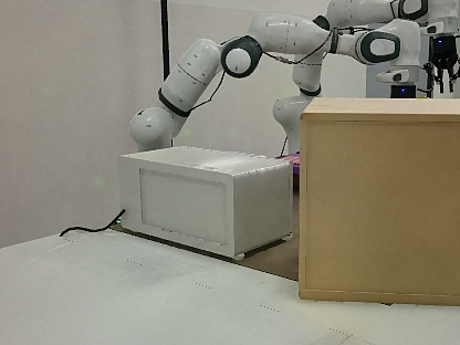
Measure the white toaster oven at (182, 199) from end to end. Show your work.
True size ≈ 41.6 cm
Edge pixels: (119, 192), (291, 211)
Size in the image = √((291 − 119)² + (211 − 192)²) = 173 px
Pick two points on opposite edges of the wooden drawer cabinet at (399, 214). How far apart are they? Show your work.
True size ≈ 38.7 cm
Edge pixels: (396, 303), (405, 98)
Size in the image = √((405 − 396)² + (303 − 98)²) = 205 px
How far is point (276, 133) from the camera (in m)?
3.055
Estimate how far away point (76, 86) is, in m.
2.076
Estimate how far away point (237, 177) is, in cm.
121.1
